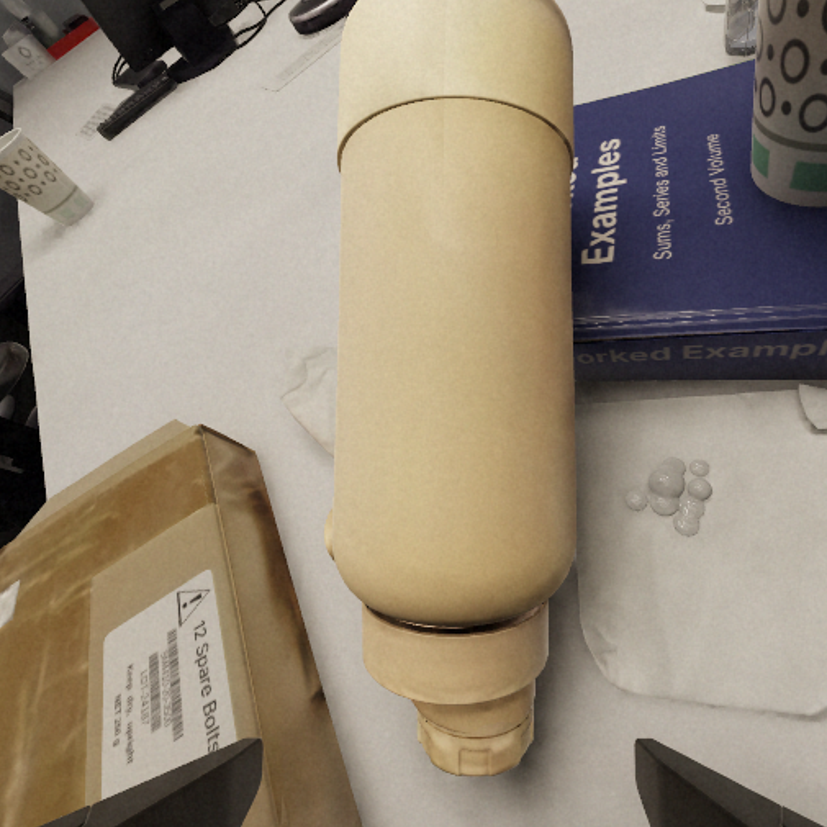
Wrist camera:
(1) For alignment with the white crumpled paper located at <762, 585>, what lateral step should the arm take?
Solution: right: 113 millimeters
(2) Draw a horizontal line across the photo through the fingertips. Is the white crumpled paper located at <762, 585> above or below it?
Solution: above
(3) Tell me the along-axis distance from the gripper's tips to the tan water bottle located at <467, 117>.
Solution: 22 millimeters
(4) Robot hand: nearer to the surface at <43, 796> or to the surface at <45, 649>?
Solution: the surface at <43, 796>
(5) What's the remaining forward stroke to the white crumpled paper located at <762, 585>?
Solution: 62 millimeters
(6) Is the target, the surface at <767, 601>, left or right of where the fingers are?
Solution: right
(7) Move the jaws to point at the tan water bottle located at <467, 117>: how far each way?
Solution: right: 4 millimeters, up: 170 millimeters
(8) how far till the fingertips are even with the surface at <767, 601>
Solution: 59 millimeters
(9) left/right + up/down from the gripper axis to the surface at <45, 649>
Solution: left: 186 millimeters, down: 27 millimeters
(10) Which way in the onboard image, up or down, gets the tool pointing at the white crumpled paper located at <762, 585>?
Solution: up
